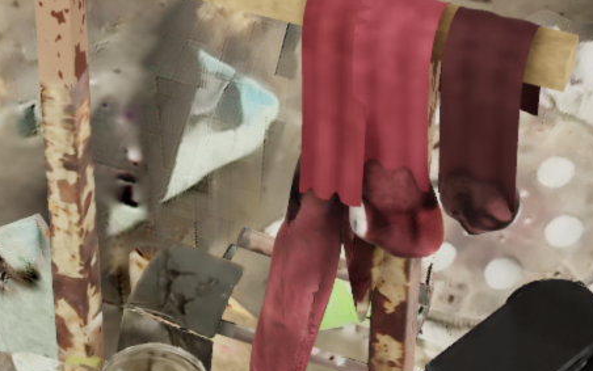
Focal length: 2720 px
distance the red cloth at (378, 63) to the point at (362, 84)	3 cm
the red cloth at (378, 63) distance from lens	234 cm
measured distance the point at (576, 342) to the point at (358, 12)	34 cm
the point at (344, 164) depth value	244 cm
